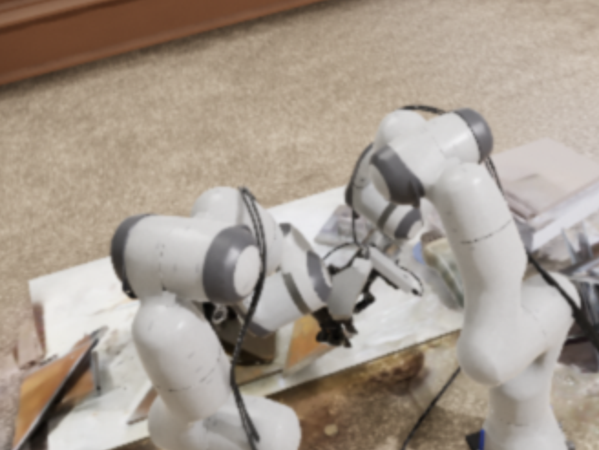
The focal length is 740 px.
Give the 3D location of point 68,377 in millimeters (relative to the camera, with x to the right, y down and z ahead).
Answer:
(-543, 359, 1747)

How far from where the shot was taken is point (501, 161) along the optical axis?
2013mm

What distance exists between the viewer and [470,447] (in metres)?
1.459

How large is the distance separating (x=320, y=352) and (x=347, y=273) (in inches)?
9.60

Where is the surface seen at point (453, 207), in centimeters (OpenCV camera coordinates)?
(24.0, -2.7, 113.8)

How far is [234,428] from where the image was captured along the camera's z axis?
3.668 feet

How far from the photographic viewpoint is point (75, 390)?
1.730m

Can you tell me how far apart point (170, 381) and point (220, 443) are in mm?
182

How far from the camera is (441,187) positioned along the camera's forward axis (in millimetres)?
1149

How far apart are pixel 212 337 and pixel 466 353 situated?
16.56 inches

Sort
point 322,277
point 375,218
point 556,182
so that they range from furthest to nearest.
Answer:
point 556,182 → point 375,218 → point 322,277

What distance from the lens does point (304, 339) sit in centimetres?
171.6

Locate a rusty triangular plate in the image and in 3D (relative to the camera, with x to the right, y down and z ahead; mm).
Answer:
[88, 386], at (-492, 377, 1731)

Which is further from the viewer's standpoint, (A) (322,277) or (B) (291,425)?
(A) (322,277)

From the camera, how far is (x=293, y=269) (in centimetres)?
133.4

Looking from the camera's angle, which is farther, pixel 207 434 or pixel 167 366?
pixel 207 434

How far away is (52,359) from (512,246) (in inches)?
47.20

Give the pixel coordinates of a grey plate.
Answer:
(559, 178)

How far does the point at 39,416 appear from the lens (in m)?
1.681
